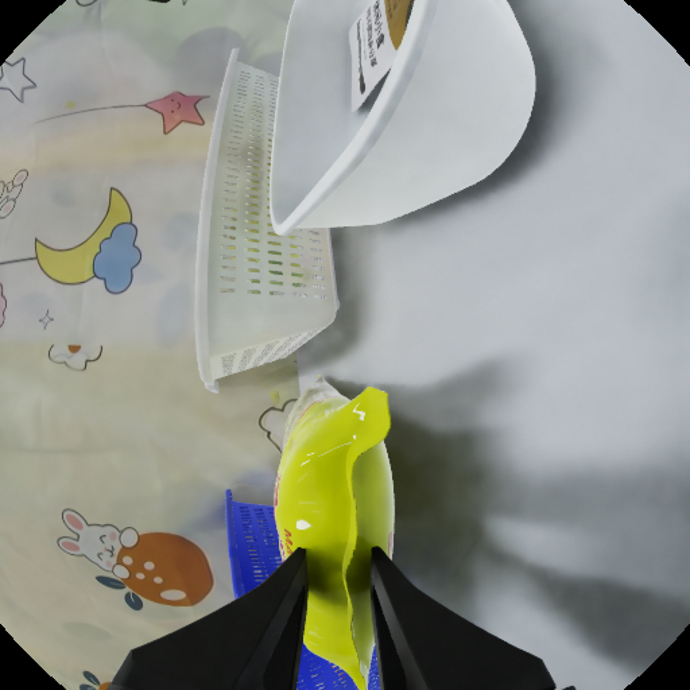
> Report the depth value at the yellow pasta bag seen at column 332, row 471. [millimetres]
84 mm
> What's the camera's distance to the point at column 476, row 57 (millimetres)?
42 mm
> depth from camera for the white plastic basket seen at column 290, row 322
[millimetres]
199 mm
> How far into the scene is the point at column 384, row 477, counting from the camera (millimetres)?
94 mm
